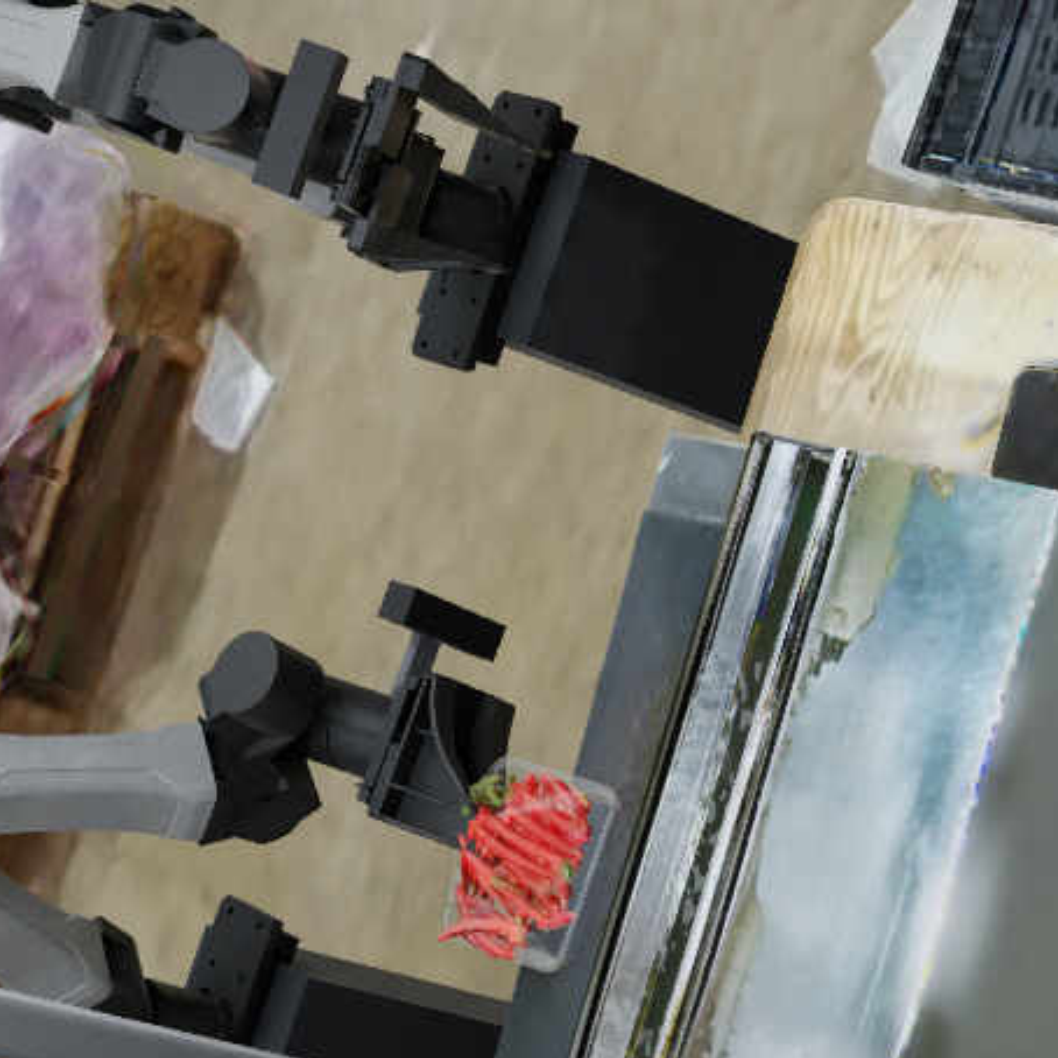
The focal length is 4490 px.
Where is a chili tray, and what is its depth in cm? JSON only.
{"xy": [490, 898], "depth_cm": 279.8}
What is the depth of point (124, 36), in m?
2.753
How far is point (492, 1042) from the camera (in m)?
3.278
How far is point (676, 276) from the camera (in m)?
3.210
